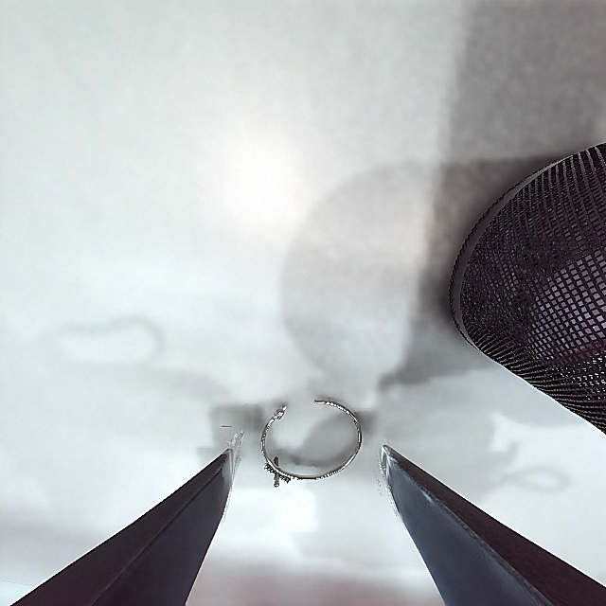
Is the spot at pixel x=97, y=296 less than 7 inches out from the lens? True or false?
true

Is the silver bracelet at x=279, y=472 less than 6 inches out from the lens? True or false?
true

Is the spot at pixel x=58, y=210 less than 2 inches out from the lens? True or false?
false

Is the spot at pixel x=344, y=292 less than 4.3 inches out from the lens? True or false?
true

Is the spot at pixel x=501, y=483 less than 9 inches out from the lens? True or false?
true

Is the spot at pixel x=259, y=427 less than 5 inches out from the lens? True or false?
true

